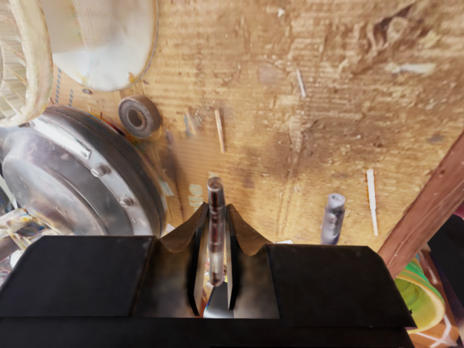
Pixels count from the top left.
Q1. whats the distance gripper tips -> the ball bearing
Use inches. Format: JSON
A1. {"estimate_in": 4.3}

